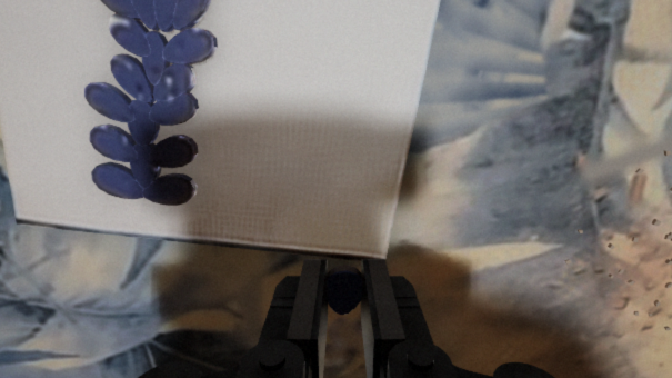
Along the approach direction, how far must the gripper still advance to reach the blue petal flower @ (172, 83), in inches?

Around 1.5 inches.

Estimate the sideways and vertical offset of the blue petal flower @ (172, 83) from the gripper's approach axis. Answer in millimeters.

57 millimeters to the left; 59 millimeters up.

